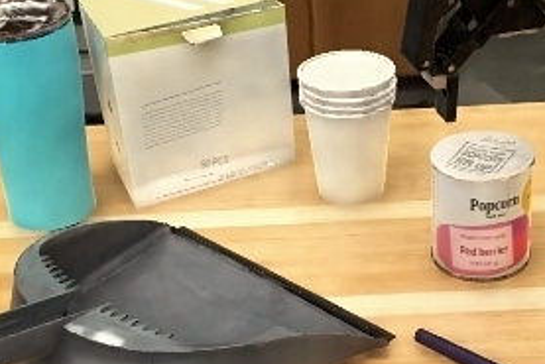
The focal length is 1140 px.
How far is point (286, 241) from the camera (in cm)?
91.2
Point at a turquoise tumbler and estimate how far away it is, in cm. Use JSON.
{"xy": [42, 183], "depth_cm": 92.1}
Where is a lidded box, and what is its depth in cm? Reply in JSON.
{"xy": [217, 50], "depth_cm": 93.6}
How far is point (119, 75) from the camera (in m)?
0.906
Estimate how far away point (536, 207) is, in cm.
93.3
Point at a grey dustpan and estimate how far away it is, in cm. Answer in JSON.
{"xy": [142, 357], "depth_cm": 68.0}
